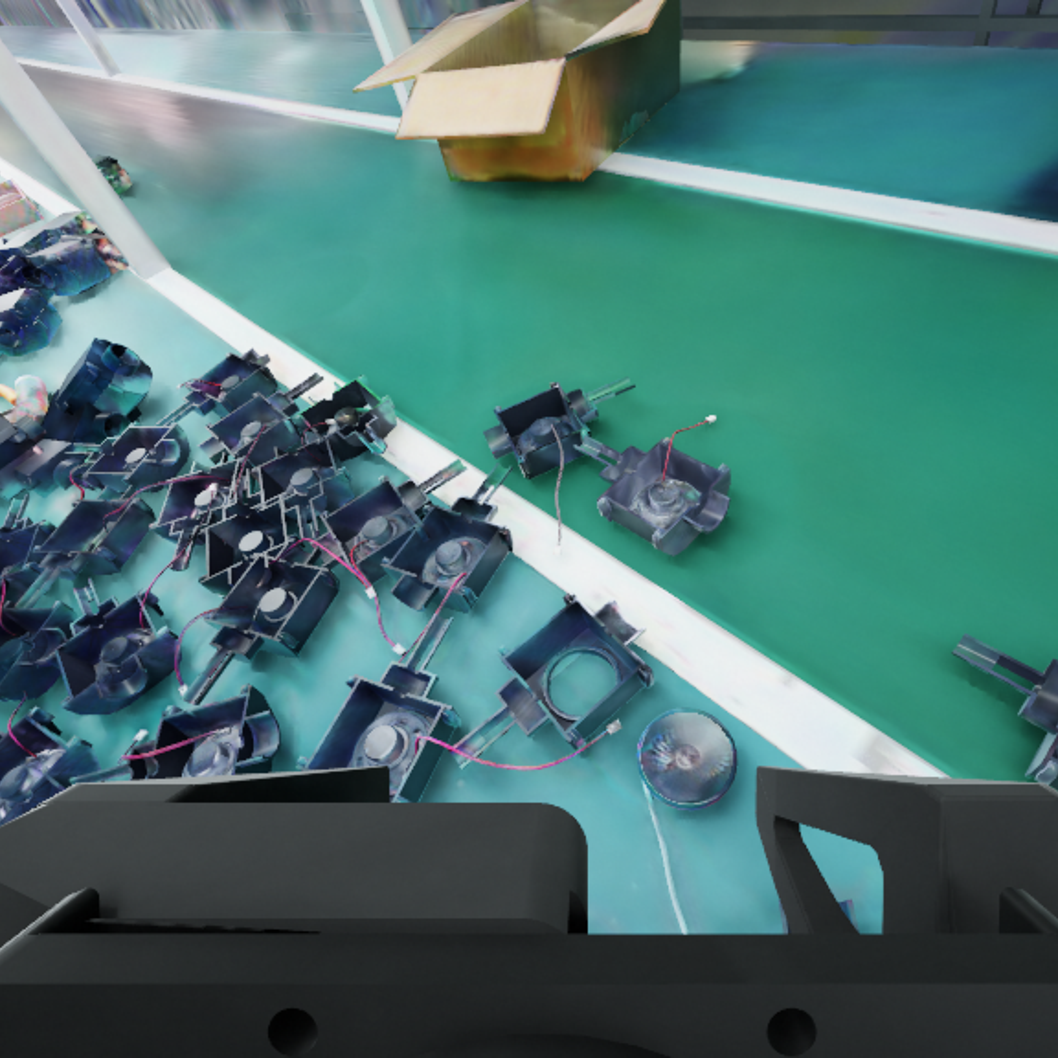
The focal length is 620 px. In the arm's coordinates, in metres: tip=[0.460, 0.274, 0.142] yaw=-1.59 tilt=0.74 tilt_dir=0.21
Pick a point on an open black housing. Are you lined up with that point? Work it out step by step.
Open black housing: at (388, 735)
Spot straight below the gripper: (656, 903)
Error right in the picture ~ -0.137 m
Error up in the picture ~ 0.080 m
Picture right, in the arm's axes = (cos(yaw), sin(yaw)) = (cos(-1.59), sin(-1.59)) = (-0.019, -1.000)
Picture up, in the arm's axes = (-sin(yaw), cos(yaw)) = (1.000, -0.019)
Move = error right * picture right + error up * picture up = -0.137 * (-0.019, -1.000) + 0.080 * (1.000, -0.019) = (0.083, 0.135) m
Goal = tip + move = (0.460, 0.274) + (0.083, 0.135) = (0.543, 0.409) m
Distance to move = sqrt(0.083**2 + 0.135**2) = 0.158 m
Lined up (within 0.02 m)? 0.158 >= 0.02, so no
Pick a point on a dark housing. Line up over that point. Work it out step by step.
Dark housing: at (434, 564)
Spot straight below the gripper: (656, 903)
Error right in the picture ~ -0.134 m
Error up in the picture ~ 0.200 m
Picture right, in the arm's axes = (cos(yaw), sin(yaw)) = (cos(-1.59), sin(-1.59)) = (-0.019, -1.000)
Picture up, in the arm's axes = (-sin(yaw), cos(yaw)) = (1.000, -0.019)
Move = error right * picture right + error up * picture up = -0.134 * (-0.019, -1.000) + 0.200 * (1.000, -0.019) = (0.203, 0.130) m
Goal = tip + move = (0.460, 0.274) + (0.203, 0.130) = (0.663, 0.404) m
Distance to move = sqrt(0.203**2 + 0.130**2) = 0.241 m
Lined up before moving (within 0.02 m)? 0.241 >= 0.02, so no
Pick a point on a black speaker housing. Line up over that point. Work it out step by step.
Black speaker housing: at (662, 491)
Spot straight below the gripper: (656, 903)
Error right in the picture ~ 0.024 m
Error up in the picture ~ 0.228 m
Picture right, in the arm's axes = (cos(yaw), sin(yaw)) = (cos(-1.59), sin(-1.59)) = (-0.019, -1.000)
Picture up, in the arm's axes = (-sin(yaw), cos(yaw)) = (1.000, -0.019)
Move = error right * picture right + error up * picture up = 0.024 * (-0.019, -1.000) + 0.228 * (1.000, -0.019) = (0.228, -0.028) m
Goal = tip + move = (0.460, 0.274) + (0.228, -0.028) = (0.688, 0.246) m
Distance to move = sqrt(0.228**2 + (-0.028)**2) = 0.230 m
Lined up before moving (within 0.02 m)? 0.230 >= 0.02, so no
